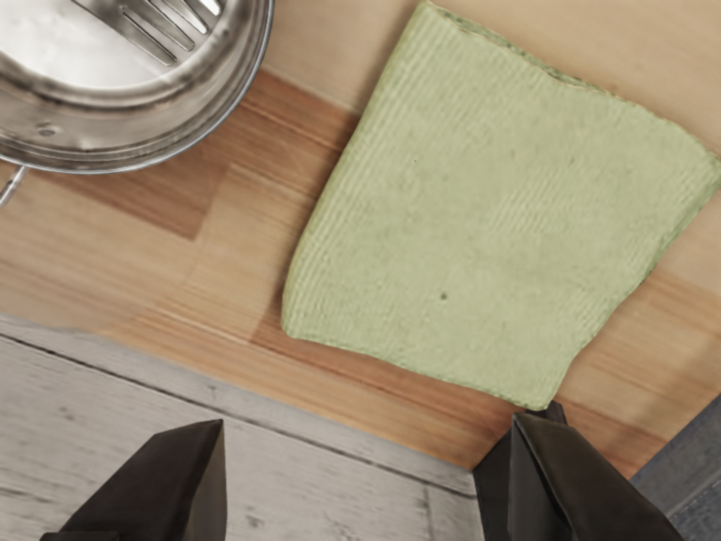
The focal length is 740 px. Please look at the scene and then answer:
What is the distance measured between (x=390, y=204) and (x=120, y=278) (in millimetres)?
91

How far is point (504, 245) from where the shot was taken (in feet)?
0.730

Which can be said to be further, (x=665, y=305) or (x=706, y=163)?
(x=665, y=305)

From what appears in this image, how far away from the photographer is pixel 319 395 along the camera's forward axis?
0.870 feet

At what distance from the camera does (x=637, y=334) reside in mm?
253

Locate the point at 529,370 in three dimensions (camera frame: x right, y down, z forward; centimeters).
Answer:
(5.7, 3.4, 24.9)

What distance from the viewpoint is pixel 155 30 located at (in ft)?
0.625

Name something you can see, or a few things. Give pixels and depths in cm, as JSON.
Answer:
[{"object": "green cloth", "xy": [444, 180], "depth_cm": 20.6}]

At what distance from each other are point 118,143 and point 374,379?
12.3 cm

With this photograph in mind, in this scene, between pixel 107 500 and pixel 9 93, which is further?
pixel 9 93

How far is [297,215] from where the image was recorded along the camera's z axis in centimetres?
22.4

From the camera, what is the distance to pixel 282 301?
0.242 metres

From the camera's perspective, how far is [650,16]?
0.193 metres

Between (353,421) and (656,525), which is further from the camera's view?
(353,421)

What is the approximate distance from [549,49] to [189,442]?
5.47 inches

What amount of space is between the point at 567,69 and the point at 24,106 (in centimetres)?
14.4

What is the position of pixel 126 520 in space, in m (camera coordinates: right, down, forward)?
(-0.033, 0.035, 0.104)

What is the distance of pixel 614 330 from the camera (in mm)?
251
